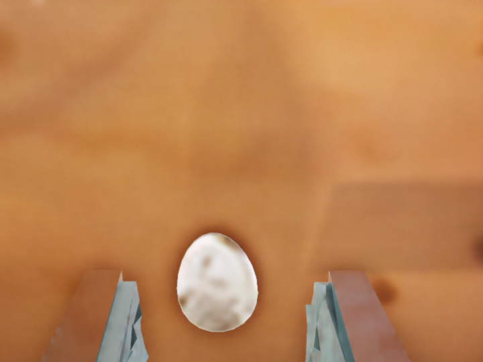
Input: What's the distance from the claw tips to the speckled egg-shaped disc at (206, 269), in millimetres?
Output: 23 mm
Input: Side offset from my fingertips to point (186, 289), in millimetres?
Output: Left: 7 mm
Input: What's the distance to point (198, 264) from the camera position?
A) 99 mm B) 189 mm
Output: A) 99 mm
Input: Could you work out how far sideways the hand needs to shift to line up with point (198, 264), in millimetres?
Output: Left: 5 mm
